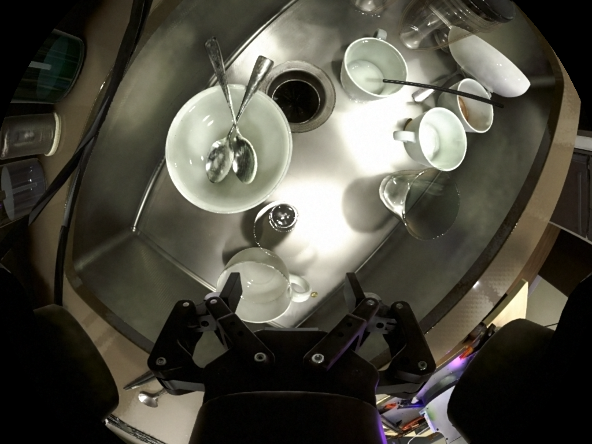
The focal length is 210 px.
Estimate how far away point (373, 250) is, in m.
0.352
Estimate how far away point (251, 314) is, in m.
0.313
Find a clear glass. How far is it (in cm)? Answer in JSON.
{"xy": [426, 199], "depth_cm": 27.3}
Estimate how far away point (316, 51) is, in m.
0.256
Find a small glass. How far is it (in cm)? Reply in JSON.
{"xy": [288, 226], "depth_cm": 32.5}
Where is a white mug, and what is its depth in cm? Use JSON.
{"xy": [359, 56], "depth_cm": 20.5}
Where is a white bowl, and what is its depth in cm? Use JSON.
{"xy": [222, 163], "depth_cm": 25.6}
